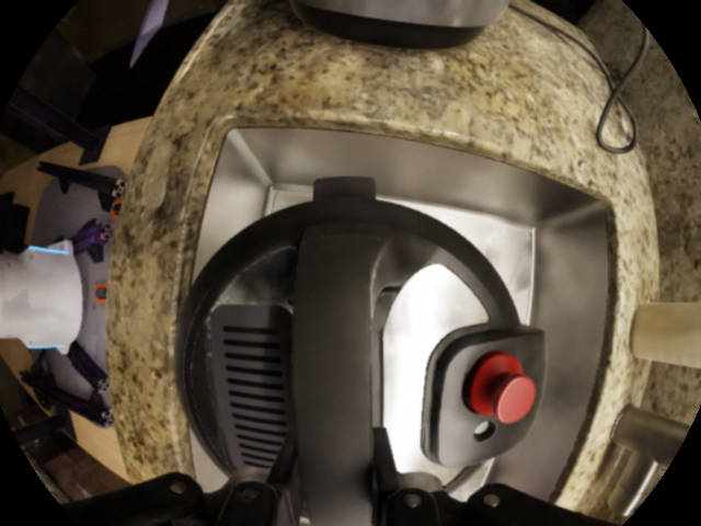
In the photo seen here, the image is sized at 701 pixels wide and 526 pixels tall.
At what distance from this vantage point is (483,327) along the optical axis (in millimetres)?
118

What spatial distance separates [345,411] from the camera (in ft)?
0.214

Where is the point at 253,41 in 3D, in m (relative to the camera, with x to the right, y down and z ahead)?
(-0.098, -0.223, 0.182)

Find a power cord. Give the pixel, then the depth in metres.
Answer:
(604, 115), 0.148 metres

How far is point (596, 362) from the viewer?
0.566ft

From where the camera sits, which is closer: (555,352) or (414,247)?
(414,247)

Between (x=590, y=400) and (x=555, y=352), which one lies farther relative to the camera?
(x=555, y=352)

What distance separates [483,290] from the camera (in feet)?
0.393

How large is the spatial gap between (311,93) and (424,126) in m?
0.091

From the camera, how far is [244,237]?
129 mm

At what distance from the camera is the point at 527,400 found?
3.19 inches

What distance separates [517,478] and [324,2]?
56.9 centimetres

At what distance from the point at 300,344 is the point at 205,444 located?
0.120 meters

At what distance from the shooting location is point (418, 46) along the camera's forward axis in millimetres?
168

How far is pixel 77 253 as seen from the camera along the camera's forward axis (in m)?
0.262

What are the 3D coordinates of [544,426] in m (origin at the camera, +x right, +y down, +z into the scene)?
(0.245, 0.207, 0.217)

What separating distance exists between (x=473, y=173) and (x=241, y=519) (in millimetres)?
272

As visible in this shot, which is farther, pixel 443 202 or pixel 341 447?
pixel 443 202
